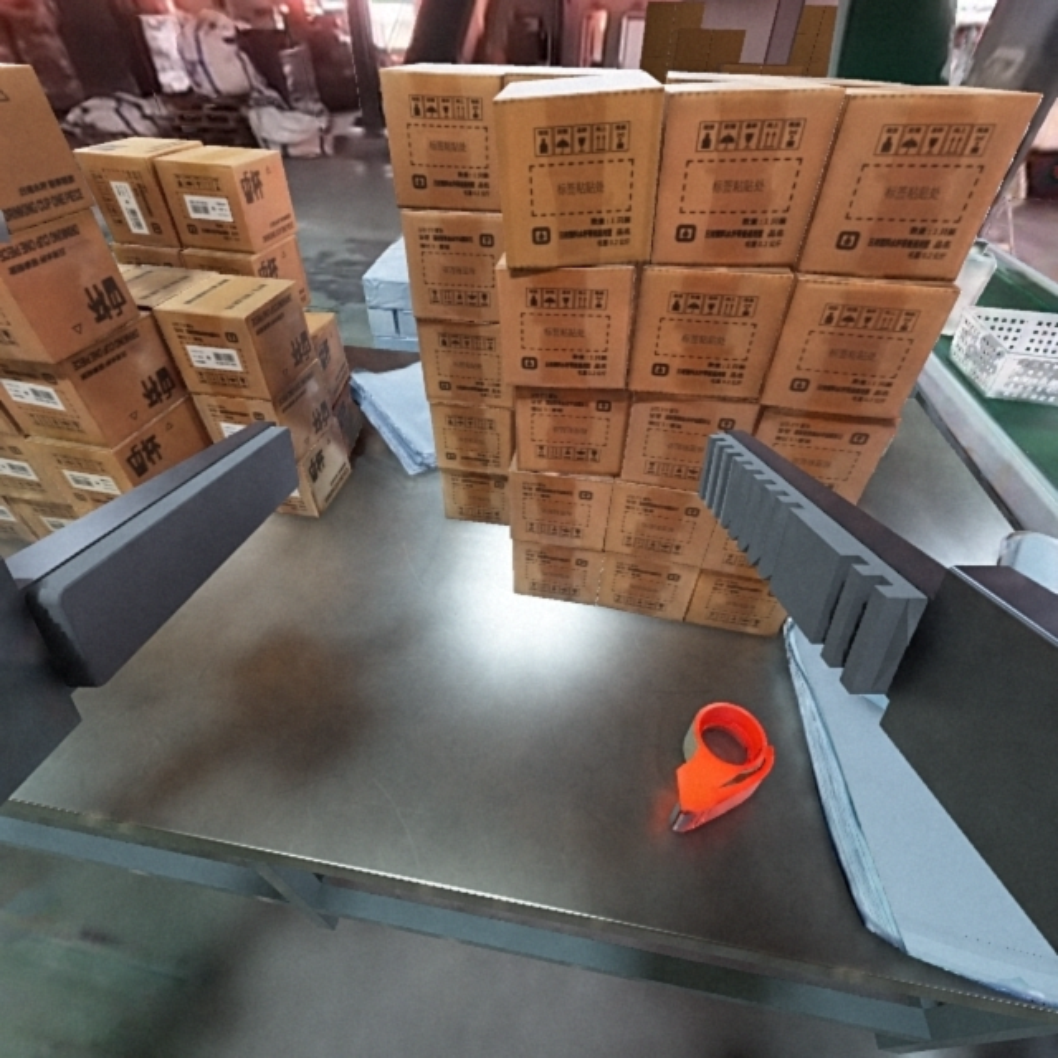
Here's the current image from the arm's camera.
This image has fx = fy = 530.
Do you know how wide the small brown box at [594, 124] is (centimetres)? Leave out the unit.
12.7
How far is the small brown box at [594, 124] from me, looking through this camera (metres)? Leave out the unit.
0.405
